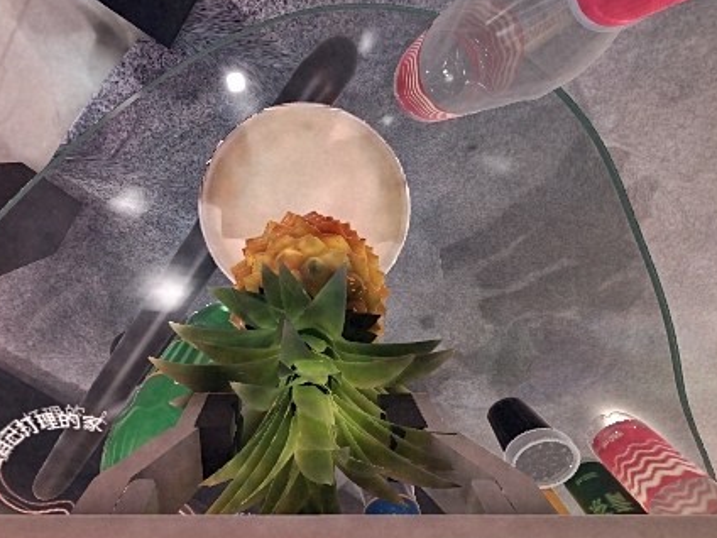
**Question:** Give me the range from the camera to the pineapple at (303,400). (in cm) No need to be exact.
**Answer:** 9

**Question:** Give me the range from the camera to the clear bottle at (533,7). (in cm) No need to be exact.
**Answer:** 14

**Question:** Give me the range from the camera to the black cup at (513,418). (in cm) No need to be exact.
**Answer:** 41

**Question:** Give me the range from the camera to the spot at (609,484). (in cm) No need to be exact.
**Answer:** 45

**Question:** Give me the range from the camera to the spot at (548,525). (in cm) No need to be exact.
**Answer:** 6

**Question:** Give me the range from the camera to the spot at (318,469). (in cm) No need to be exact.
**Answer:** 8

